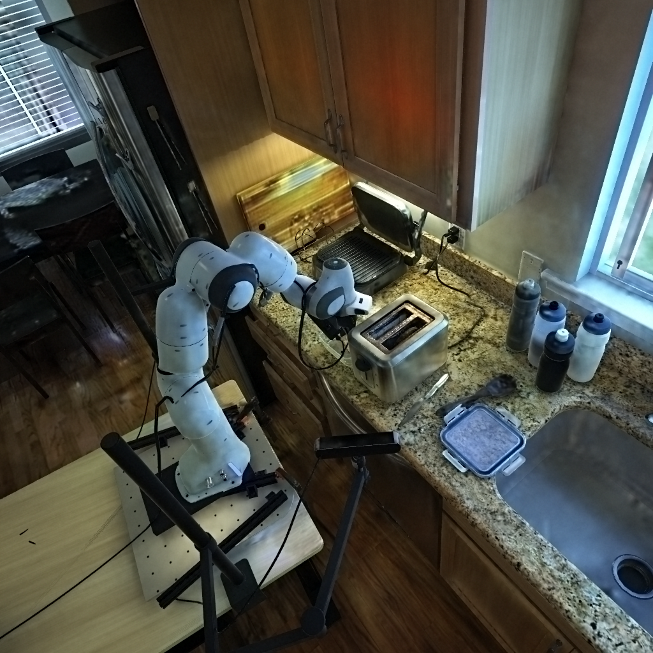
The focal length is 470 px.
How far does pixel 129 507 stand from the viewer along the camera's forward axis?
1389 mm

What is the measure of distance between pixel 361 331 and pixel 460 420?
37.0cm

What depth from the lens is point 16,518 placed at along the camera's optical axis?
1.43 metres

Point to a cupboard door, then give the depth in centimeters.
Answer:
(393, 125), 114.5 centimeters

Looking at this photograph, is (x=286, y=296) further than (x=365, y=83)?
Yes

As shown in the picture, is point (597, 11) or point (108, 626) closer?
point (597, 11)

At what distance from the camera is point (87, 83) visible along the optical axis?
57.84 inches

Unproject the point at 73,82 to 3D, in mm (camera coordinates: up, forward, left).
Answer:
(900, 1749, 933)

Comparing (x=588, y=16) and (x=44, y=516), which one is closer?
(x=588, y=16)

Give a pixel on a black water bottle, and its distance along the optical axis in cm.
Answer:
(557, 361), 124.0 cm

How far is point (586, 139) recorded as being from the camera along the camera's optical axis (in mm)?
1103

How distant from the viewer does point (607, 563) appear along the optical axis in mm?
1246

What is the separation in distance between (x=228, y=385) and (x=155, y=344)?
36.2cm

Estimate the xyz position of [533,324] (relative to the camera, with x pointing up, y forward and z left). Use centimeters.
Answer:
(0.6, 137.9, -60.2)

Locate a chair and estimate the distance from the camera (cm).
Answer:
(17, 292), 249.0 cm

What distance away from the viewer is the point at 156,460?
4.880ft

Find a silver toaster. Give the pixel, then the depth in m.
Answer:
(393,366), 1.267 m

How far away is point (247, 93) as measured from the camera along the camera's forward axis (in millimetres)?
1603

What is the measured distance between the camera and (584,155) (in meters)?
1.13

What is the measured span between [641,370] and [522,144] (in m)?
0.70

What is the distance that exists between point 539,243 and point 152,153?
4.078 ft

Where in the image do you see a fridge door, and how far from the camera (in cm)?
(112, 90), 138.5 cm
